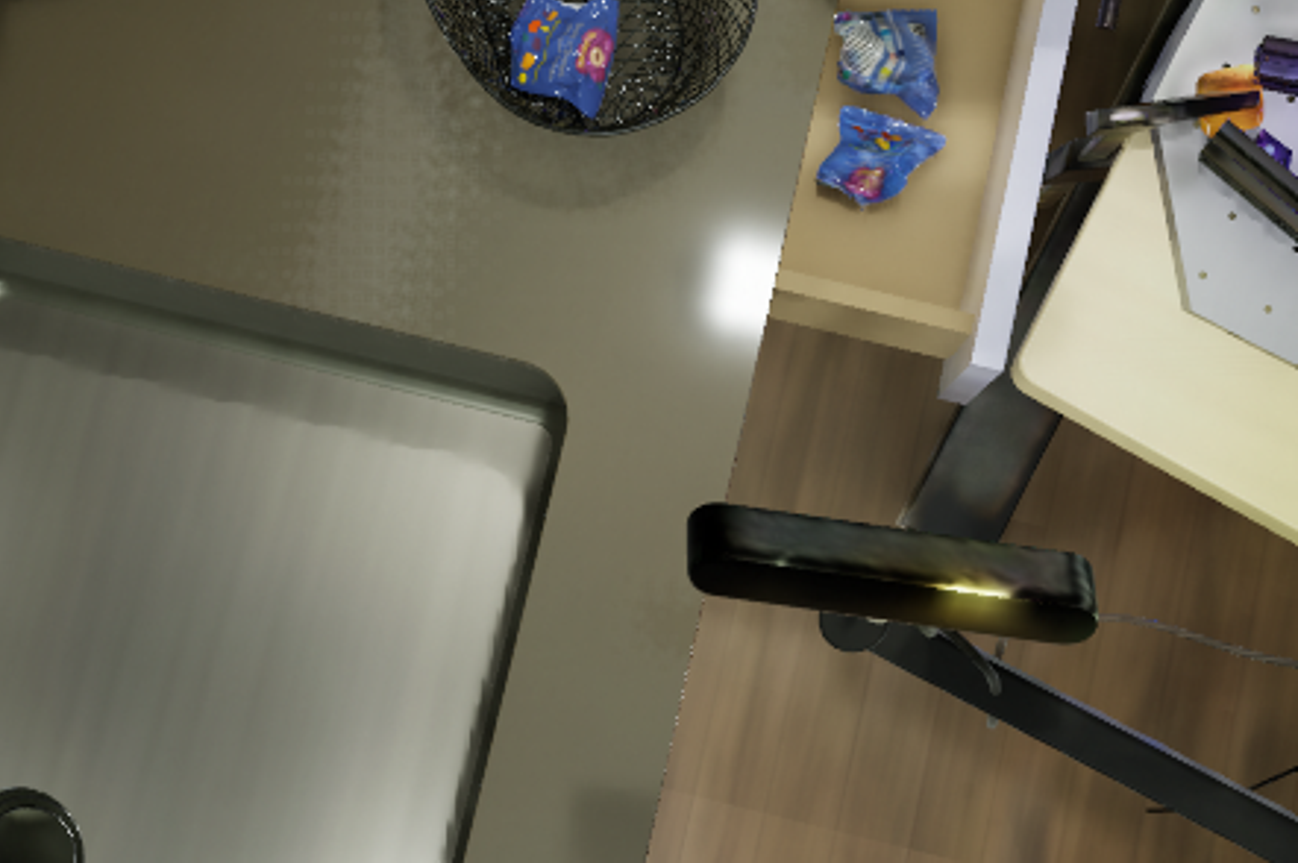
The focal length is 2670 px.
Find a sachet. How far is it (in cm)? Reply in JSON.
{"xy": [585, 57], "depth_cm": 150.5}
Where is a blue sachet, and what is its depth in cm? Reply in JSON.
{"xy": [873, 157], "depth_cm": 166.5}
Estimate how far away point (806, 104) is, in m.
1.524
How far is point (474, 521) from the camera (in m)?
1.654
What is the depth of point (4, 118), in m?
1.525
